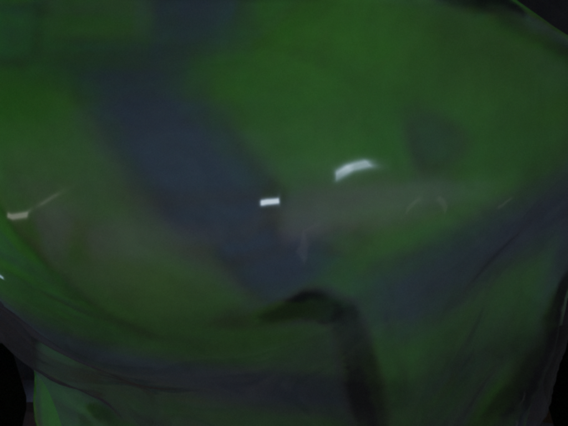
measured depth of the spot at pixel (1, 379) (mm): 107
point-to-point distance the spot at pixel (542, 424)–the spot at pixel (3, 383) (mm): 148
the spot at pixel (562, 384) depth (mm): 108
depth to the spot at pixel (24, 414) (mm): 116
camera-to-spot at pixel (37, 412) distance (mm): 146
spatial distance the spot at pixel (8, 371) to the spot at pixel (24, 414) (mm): 10
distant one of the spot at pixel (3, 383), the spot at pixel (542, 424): spot at pixel (542, 424)
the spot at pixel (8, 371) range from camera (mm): 110
